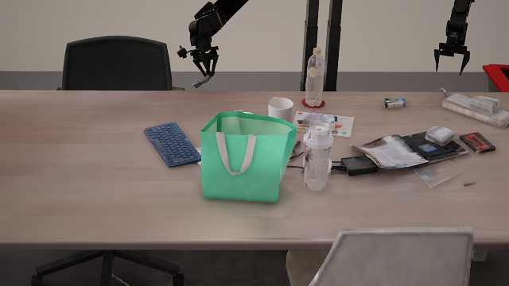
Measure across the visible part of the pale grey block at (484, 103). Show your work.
Real size ~ 10.5 cm
Opposite edges: (470, 100), (498, 107)
Apparent size = sqrt((498 - 470)**2 + (107 - 100)**2) = 29 px
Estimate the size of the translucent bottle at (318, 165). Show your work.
Real size ~ 21.5 cm
Opposite edges: (318, 125), (318, 190)
Apparent size = 190 - 125 = 65 px
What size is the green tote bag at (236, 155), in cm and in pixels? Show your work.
Real size ~ 27.5 cm
Opposite edges: (201, 153), (289, 158)
Apparent size = sqrt((289 - 201)**2 + (158 - 153)**2) = 88 px
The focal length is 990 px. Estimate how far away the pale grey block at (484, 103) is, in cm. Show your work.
Depth = focal length * real size / apparent size = 990 * 10.5 / 29 = 358.4 cm
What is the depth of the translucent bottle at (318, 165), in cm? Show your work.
Depth = focal length * real size / apparent size = 990 * 21.5 / 65 = 327.5 cm
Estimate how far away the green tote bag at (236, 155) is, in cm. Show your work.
Depth = focal length * real size / apparent size = 990 * 27.5 / 88 = 309.4 cm
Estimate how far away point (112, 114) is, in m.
3.58
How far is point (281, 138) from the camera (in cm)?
299.4
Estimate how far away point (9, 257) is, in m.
4.05
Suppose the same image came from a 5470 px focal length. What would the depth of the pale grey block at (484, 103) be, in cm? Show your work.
Depth = focal length * real size / apparent size = 5470 * 10.5 / 29 = 1980.5 cm
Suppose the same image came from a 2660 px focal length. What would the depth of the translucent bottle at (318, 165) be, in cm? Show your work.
Depth = focal length * real size / apparent size = 2660 * 21.5 / 65 = 879.8 cm
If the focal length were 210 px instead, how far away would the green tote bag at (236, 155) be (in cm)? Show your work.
Depth = focal length * real size / apparent size = 210 * 27.5 / 88 = 65.6 cm
